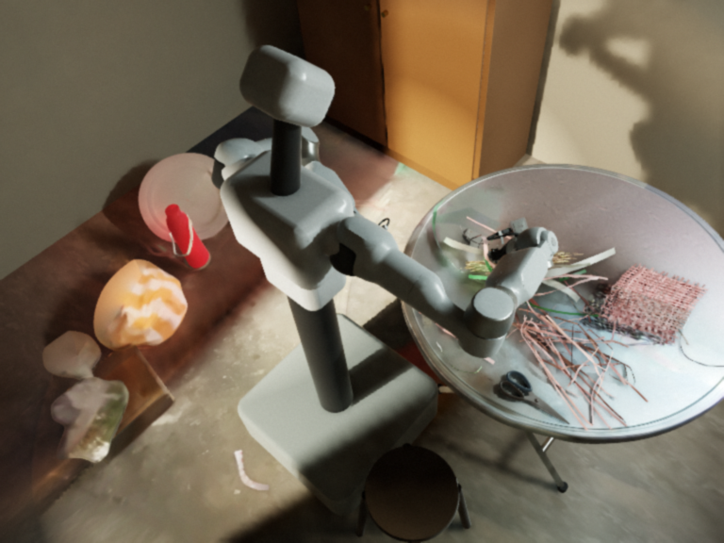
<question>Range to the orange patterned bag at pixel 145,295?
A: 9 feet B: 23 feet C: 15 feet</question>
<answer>A</answer>
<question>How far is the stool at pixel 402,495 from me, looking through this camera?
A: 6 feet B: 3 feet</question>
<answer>A</answer>
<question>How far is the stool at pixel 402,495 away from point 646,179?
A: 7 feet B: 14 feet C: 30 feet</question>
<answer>A</answer>
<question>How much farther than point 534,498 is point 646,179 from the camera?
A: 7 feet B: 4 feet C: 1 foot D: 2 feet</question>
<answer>D</answer>
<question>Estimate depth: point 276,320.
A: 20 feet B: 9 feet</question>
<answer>B</answer>
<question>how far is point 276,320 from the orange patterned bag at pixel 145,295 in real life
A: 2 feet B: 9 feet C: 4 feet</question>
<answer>A</answer>
